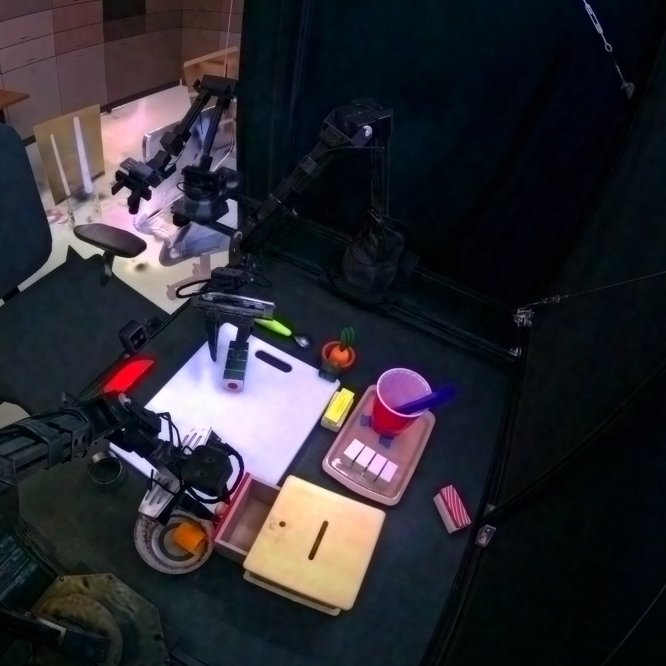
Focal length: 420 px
Along the viewing direction, how far away is the wooden box at (310, 539)? A rough figure will do. 20 inches
What distance separates the spot at (419, 84) from the camera? A rough figure will do. 32 inches
Say how far the wooden box at (310, 539) is from the spot at (374, 349). A rough figure will do. 19 inches
How far back from the lens is the red cup at (391, 389)? A rough figure will do. 30 inches
How far is the spot at (54, 505) from where the picture was taken? A rough figure will do. 21 inches
